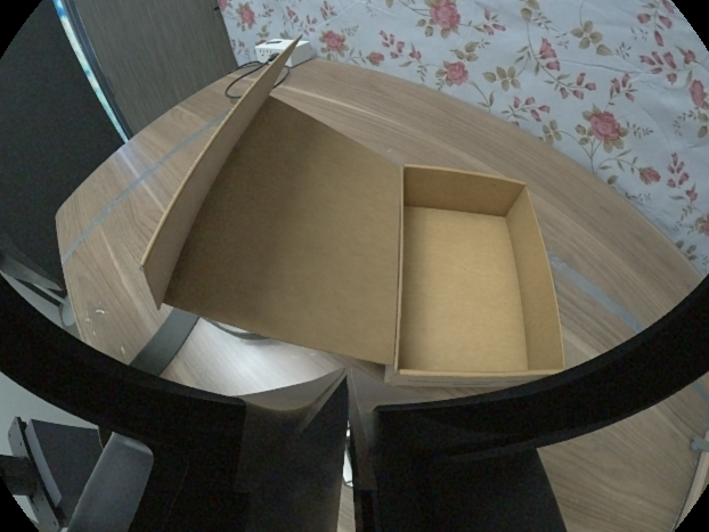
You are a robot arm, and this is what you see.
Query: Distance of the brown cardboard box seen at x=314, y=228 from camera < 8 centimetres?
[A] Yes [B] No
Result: [B]
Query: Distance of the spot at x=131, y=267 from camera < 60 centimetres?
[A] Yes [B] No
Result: [A]
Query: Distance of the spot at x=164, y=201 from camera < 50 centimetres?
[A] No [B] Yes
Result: [B]
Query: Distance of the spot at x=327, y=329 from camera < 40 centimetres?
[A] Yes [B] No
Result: [A]
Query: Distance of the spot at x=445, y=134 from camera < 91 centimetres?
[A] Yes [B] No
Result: [A]
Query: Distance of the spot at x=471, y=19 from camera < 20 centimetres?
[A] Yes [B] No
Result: [B]
